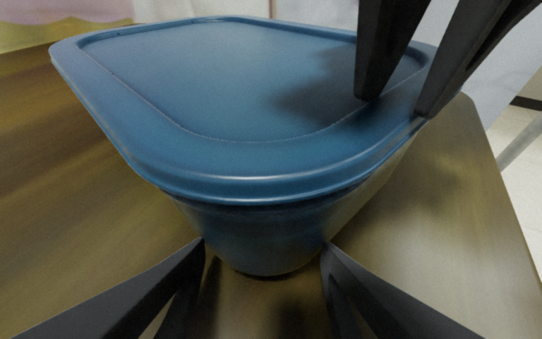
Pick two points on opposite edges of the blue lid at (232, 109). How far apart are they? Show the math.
True size ≈ 12.8 cm
Edges: (75, 94), (421, 128)
Apparent size = √((421 − 75)² + (128 − 94)²) = 348 px
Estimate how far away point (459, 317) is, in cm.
11.4
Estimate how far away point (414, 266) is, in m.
0.13
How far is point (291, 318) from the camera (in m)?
0.11
